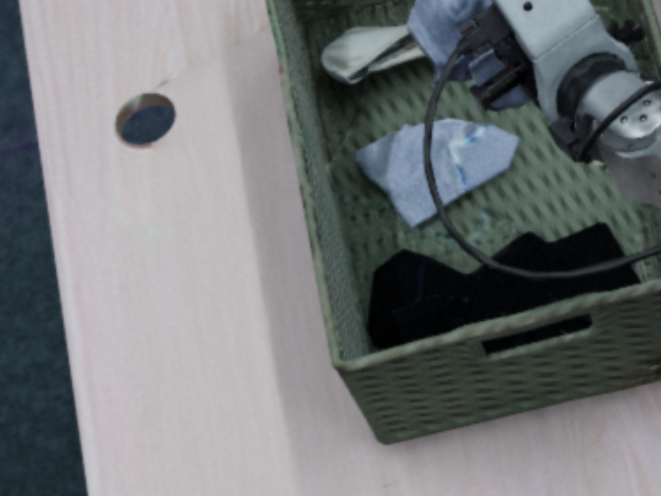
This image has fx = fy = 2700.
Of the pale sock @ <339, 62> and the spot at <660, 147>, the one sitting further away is the pale sock @ <339, 62>.
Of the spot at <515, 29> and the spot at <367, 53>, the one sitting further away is the spot at <367, 53>.
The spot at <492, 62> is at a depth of 1.76 meters.
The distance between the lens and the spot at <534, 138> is 1.95 meters.
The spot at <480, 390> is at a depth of 1.80 meters.
